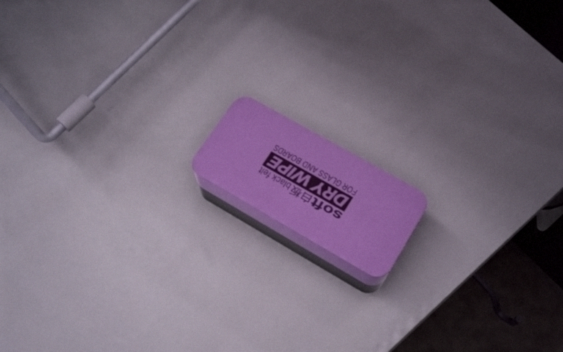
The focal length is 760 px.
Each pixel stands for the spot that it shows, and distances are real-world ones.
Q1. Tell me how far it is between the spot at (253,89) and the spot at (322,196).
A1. It's about 0.09 metres.

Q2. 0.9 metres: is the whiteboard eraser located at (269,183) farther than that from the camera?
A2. No.

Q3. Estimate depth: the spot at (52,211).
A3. That's 0.39 metres.

